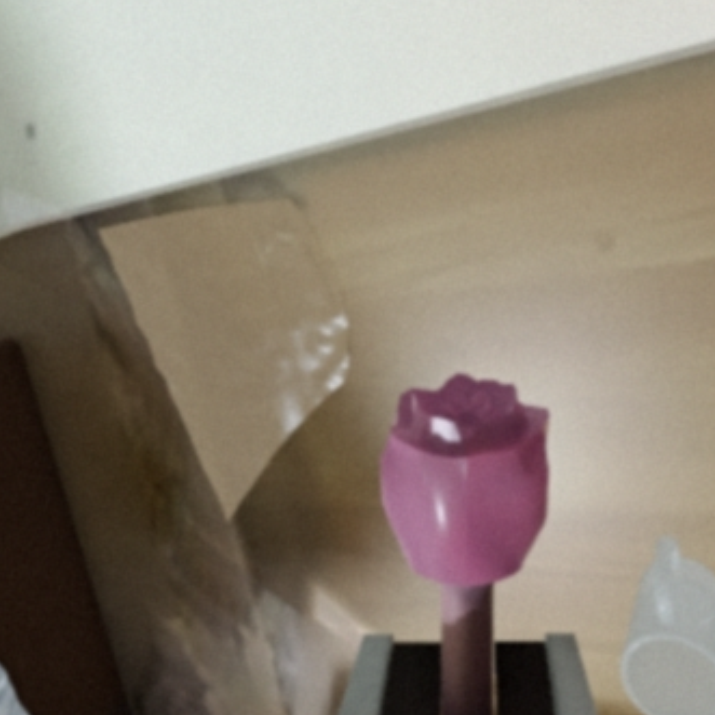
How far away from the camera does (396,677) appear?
93mm

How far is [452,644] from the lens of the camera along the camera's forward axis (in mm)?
84

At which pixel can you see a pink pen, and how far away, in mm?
[478, 513], 68 mm

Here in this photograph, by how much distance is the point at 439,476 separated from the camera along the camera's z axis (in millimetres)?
68

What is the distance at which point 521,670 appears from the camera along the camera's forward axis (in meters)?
0.090
